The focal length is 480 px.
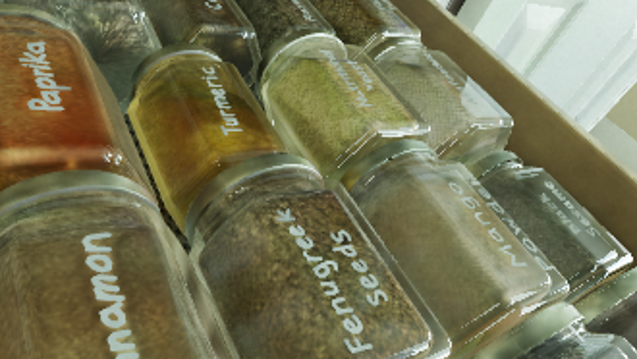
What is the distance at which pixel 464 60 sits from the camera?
360 millimetres

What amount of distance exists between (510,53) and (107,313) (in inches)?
25.02

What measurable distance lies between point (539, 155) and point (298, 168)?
0.196 m

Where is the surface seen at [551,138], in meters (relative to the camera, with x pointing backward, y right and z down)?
(-0.315, 0.148, -0.026)

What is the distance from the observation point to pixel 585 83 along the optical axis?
88.1cm

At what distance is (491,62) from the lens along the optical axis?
0.343 m

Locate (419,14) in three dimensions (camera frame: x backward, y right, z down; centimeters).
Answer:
(-38.8, 7.9, -12.9)

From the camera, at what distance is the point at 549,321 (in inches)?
7.46

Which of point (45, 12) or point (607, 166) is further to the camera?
point (607, 166)

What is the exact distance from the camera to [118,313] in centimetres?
12.1

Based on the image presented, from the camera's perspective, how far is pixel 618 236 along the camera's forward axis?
0.948ft

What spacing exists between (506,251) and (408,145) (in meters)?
0.069

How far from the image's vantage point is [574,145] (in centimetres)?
30.4

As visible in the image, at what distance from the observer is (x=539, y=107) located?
31.9 cm

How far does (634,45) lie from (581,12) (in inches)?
10.97
